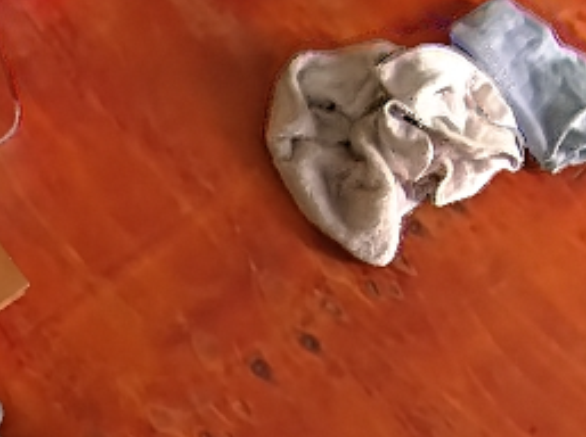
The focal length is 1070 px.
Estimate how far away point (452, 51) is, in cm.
79.4
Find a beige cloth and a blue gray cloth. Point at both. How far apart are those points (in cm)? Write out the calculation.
Beige cloth: at (308, 114), depth ≈ 74.9 cm
Blue gray cloth: at (582, 121), depth ≈ 82.1 cm
Gap across the image ≈ 21.1 cm
Depth gap = 82.1 − 74.9 = 7.2 cm
Total distance = √(gap across the image² + depth gap²) = √(21.1² + 7.2²) = 22.3 cm
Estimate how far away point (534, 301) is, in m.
0.760
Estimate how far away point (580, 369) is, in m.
0.744
